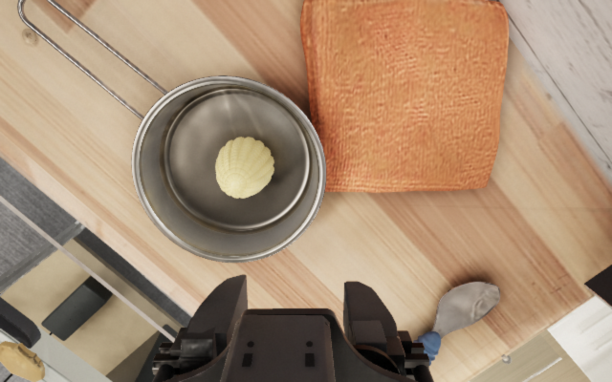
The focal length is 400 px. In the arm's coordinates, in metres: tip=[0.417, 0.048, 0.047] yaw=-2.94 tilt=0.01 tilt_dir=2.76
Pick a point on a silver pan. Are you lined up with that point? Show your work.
Silver pan: at (204, 114)
Going straight down, the gripper lands at: (296, 243)
Gap right in the picture ≈ -0.049 m
Gap up in the picture ≈ 0.077 m
Picture right, in the arm's axes = (cos(yaw), sin(yaw)) = (cos(-2.94), sin(-2.94)) = (-0.980, -0.200)
Picture up, in the arm's axes = (-sin(yaw), cos(yaw)) = (0.200, -0.980)
Move = gap right * picture right + gap up * picture up = -0.049 * (-0.980, -0.200) + 0.077 * (0.200, -0.980) = (0.063, -0.066) m
New position = tip + move = (0.417, 0.048) + (0.063, -0.066) = (0.480, -0.018) m
Distance to move = sqrt(0.063^2 + (-0.066)^2) = 0.091 m
Lined up (within 0.02 m)? 0.091 >= 0.02, so no
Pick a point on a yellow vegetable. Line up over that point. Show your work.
Yellow vegetable: at (238, 179)
Going straight down, the gripper lands at: (296, 243)
Gap right in the picture ≈ -0.026 m
Gap up in the picture ≈ 0.052 m
Picture right, in the arm's axes = (cos(yaw), sin(yaw)) = (cos(-2.94), sin(-2.94)) = (-0.980, -0.200)
Picture up, in the arm's axes = (-sin(yaw), cos(yaw)) = (0.200, -0.980)
Move = gap right * picture right + gap up * picture up = -0.026 * (-0.980, -0.200) + 0.052 * (0.200, -0.980) = (0.036, -0.046) m
New position = tip + move = (0.417, 0.048) + (0.036, -0.046) = (0.453, 0.002) m
Distance to move = sqrt(0.036^2 + (-0.046)^2) = 0.058 m
Lined up before moving (within 0.02 m)? 0.058 >= 0.02, so no
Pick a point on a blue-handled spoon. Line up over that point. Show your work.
Blue-handled spoon: at (449, 318)
Going straight down, the gripper lands at: (296, 243)
Gap right in the picture ≈ 0.099 m
Gap up in the picture ≈ -0.052 m
Picture right, in the arm's axes = (cos(yaw), sin(yaw)) = (cos(-2.94), sin(-2.94)) = (-0.980, -0.200)
Picture up, in the arm's axes = (-sin(yaw), cos(yaw)) = (0.200, -0.980)
Move = gap right * picture right + gap up * picture up = 0.099 * (-0.980, -0.200) + (-0.052) * (0.200, -0.980) = (-0.107, 0.031) m
New position = tip + move = (0.417, 0.048) + (-0.107, 0.031) = (0.310, 0.079) m
Distance to move = sqrt((-0.107)^2 + 0.031^2) = 0.111 m
Lined up before moving (within 0.02 m)? 0.111 >= 0.02, so no
